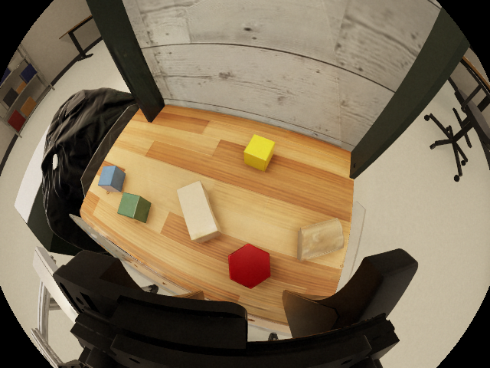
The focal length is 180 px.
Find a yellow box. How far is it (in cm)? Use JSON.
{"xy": [256, 158], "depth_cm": 20.9}
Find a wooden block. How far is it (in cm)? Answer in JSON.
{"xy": [323, 243], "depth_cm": 16.9}
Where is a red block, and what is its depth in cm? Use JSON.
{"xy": [249, 261], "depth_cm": 15.3}
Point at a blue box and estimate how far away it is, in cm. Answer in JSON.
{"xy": [109, 178], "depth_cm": 20.4}
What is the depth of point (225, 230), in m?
0.204
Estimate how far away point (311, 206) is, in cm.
21.1
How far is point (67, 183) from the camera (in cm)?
26.5
